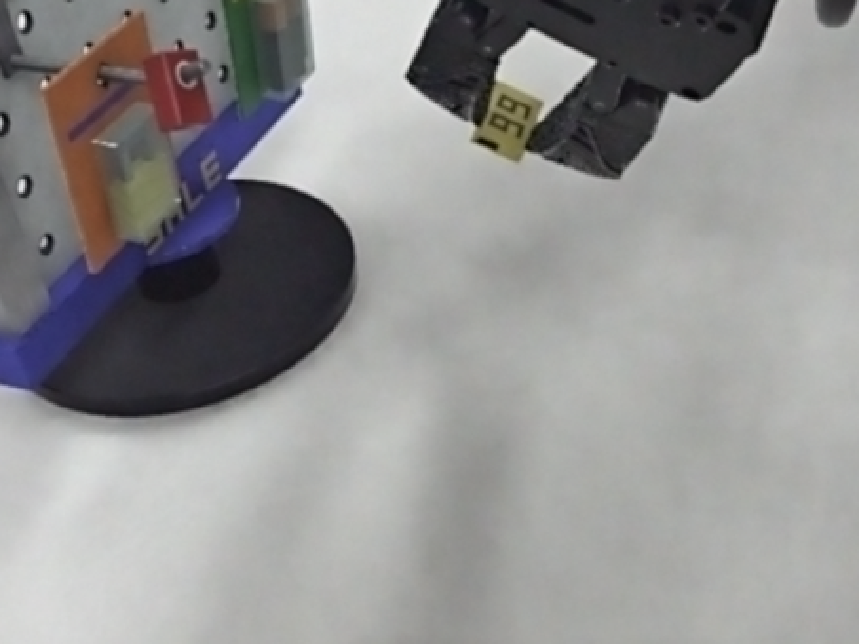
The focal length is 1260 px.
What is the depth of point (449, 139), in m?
0.621
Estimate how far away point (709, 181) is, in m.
0.571
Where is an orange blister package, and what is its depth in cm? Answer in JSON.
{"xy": [114, 209], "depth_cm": 42.2}
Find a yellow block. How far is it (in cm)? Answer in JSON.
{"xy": [521, 116], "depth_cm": 47.3}
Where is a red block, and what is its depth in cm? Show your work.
Location: (189, 111)
Opposite edges: (168, 51), (187, 128)
Span in pixels = sqrt((187 - 168)**2 + (128 - 51)**2) = 79 px
Real span ~ 2.4 cm
Depth = focal length * real span / span in pixels = 1260 * 2.4 / 79 = 38.3 cm
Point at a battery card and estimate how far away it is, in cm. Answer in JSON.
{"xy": [267, 21], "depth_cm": 48.1}
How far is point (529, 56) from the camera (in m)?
0.683
